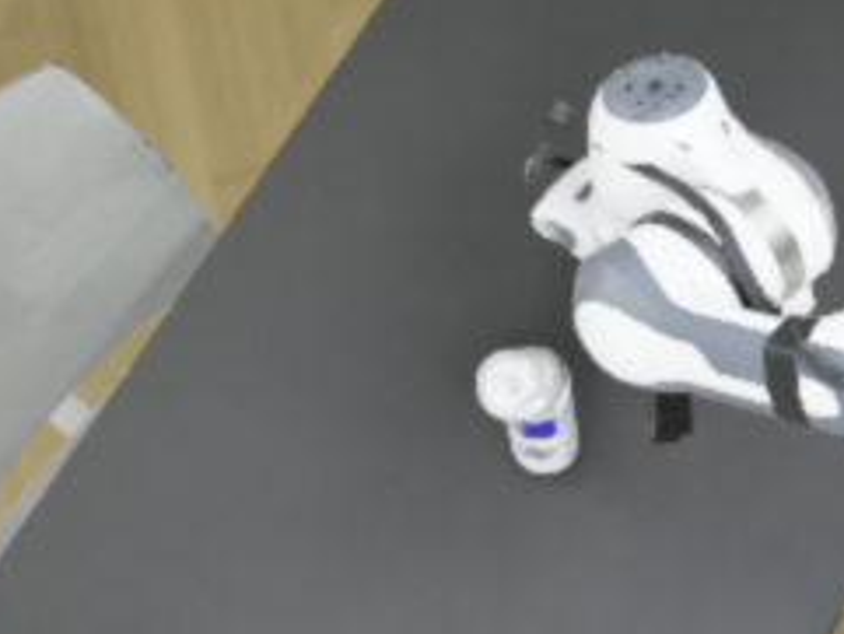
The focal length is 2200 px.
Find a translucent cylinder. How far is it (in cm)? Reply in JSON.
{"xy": [516, 383], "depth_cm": 180.8}
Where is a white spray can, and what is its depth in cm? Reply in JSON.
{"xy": [551, 436], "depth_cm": 190.4}
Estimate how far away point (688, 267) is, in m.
1.362
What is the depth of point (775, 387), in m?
1.286
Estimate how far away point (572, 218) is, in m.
1.539
